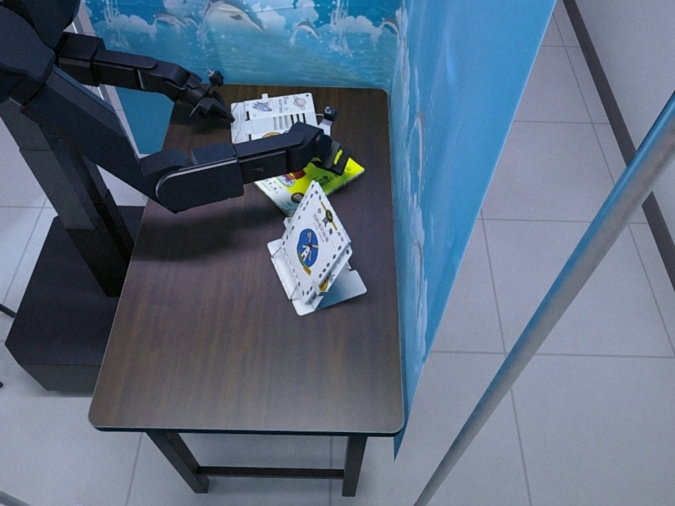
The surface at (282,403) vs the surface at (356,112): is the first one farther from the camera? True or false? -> false
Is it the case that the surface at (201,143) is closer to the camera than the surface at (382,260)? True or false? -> false
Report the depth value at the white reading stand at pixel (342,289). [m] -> I'd say 1.23m.
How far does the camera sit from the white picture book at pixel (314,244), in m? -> The white picture book at pixel (314,244) sits about 1.18m away.
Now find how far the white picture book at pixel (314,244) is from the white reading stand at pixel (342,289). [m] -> Straight line: 0.13m.
